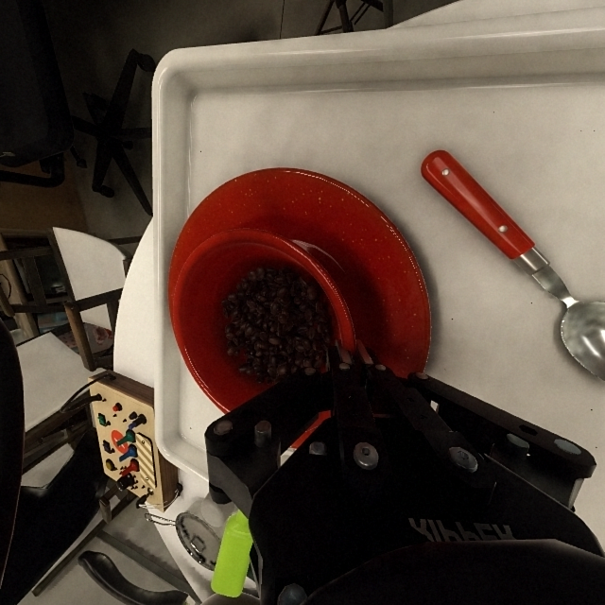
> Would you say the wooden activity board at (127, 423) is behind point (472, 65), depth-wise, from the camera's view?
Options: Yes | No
Yes
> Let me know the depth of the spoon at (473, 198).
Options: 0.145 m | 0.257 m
0.145 m
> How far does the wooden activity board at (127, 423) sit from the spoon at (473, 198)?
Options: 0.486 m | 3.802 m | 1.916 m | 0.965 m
0.486 m
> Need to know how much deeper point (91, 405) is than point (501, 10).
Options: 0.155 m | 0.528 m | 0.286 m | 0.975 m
0.975 m
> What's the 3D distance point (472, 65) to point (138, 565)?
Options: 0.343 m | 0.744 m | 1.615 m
1.615 m
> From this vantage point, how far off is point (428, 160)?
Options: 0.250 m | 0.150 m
0.150 m
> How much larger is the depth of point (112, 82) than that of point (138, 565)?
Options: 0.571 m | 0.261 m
0.261 m
